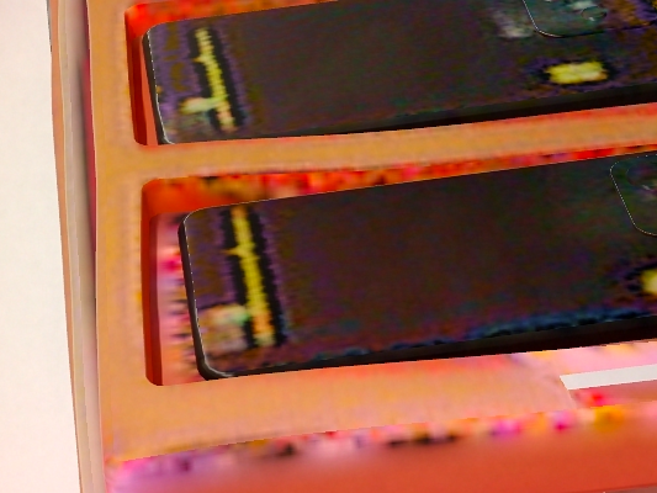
Prompt: camera to the point at (204, 466) distance pls
Response: 47.8 centimeters or so.

Prompt: how far away is the point at (356, 307) from the camera in this shot
Response: Approximately 53.1 centimeters.

Prompt: The point at (257, 1) is how far from the camera?
Response: It's roughly 66.3 centimeters from the lens.

Prompt: Please give distance of the point at (204, 466) from the point at (356, 307).
Response: roughly 7.2 centimeters

Prompt: How far is the point at (370, 334) from me, looking through this camera?
Response: Somewhere near 52.1 centimeters.

